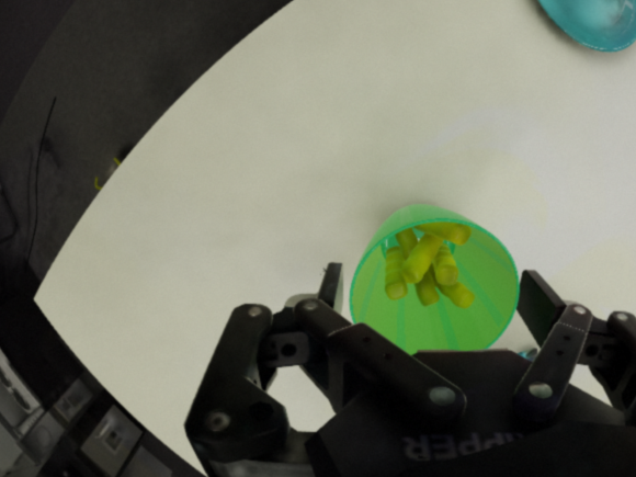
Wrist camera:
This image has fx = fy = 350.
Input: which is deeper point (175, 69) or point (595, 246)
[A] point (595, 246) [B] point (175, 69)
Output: [B] point (175, 69)
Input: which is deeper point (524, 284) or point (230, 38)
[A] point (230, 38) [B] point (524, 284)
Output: [A] point (230, 38)
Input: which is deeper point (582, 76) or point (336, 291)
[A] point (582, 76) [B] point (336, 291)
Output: [A] point (582, 76)
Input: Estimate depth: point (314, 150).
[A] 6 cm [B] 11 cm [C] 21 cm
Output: [C] 21 cm
